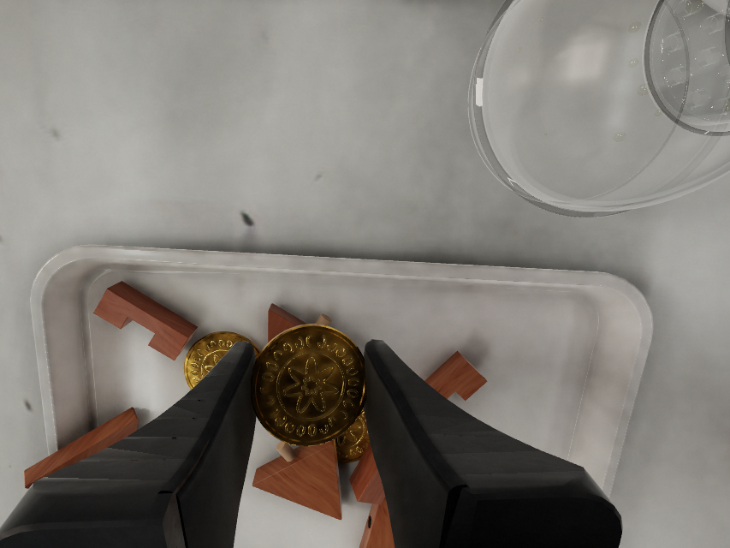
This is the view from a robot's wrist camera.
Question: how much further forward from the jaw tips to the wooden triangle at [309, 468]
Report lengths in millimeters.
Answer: 21 mm

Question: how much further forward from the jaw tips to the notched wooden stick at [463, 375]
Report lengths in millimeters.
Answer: 25 mm

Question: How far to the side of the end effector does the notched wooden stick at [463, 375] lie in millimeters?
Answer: 61 mm right

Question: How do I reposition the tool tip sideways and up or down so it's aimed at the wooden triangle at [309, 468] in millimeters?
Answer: 1 mm left, 65 mm down

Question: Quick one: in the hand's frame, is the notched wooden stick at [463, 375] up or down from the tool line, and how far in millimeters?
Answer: 22 mm down

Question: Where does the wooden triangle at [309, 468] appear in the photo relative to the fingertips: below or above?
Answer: below

